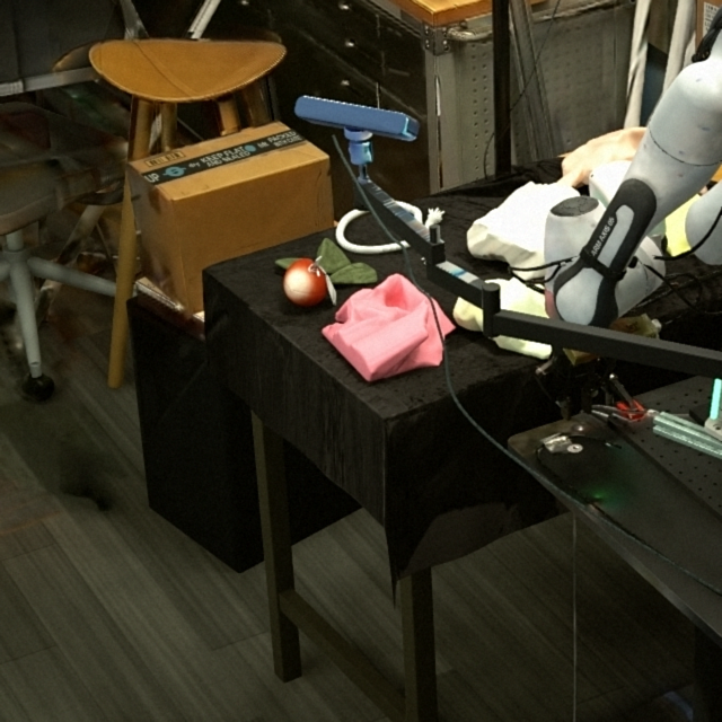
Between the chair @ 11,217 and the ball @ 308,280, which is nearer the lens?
ball

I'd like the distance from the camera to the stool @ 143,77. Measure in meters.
4.96

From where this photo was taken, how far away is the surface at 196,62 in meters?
5.02

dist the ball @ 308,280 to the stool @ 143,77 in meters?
1.33

